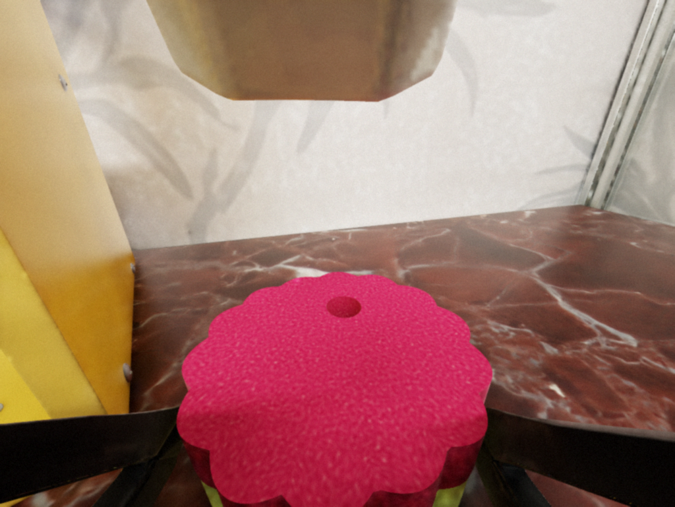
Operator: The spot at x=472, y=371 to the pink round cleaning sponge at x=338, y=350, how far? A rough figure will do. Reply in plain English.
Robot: The direct distance between the spot at x=472, y=371 and the pink round cleaning sponge at x=338, y=350 works out to 4 cm.
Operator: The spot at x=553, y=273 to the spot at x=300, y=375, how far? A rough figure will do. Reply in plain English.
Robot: The direct distance between the spot at x=553, y=273 and the spot at x=300, y=375 works out to 23 cm.
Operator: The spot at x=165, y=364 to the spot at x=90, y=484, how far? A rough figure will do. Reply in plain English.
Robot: The direct distance between the spot at x=165, y=364 and the spot at x=90, y=484 works out to 5 cm.
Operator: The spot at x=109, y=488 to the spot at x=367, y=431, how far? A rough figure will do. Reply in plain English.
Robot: The direct distance between the spot at x=109, y=488 and the spot at x=367, y=431 works out to 7 cm.
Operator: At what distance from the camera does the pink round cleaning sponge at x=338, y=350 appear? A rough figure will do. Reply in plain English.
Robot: The distance between the lens and the pink round cleaning sponge at x=338, y=350 is 10 cm.
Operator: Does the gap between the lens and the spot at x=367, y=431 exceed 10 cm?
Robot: No.
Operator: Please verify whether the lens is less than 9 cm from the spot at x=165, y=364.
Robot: No.
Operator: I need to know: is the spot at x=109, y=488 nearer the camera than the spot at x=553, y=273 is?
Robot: Yes.
